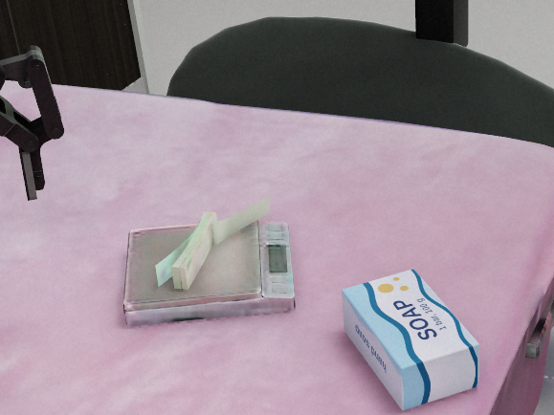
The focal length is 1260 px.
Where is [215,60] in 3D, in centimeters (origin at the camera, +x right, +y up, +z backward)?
(-9.4, 22.4, -191.8)

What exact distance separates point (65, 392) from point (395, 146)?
1.302 ft

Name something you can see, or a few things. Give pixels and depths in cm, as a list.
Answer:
- silver digital scale (262, 259): 94.3 cm

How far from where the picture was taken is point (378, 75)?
1.832 metres

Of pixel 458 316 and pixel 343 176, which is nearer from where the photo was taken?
pixel 458 316

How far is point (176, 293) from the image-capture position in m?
0.908

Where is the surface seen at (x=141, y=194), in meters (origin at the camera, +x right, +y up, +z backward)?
(-0.116, 0.011, -1.070)

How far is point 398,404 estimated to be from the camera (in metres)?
0.811

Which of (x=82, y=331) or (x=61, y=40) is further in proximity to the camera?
(x=61, y=40)

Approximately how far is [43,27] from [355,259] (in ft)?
5.440

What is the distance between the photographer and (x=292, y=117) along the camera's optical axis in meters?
1.169

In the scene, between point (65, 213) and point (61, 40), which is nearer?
point (65, 213)

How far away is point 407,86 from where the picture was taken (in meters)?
1.796

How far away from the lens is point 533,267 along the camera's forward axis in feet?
3.064

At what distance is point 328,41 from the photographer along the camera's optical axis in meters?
1.948

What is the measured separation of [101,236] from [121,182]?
0.086m

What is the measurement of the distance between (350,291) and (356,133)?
0.297 meters

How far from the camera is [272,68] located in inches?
74.00
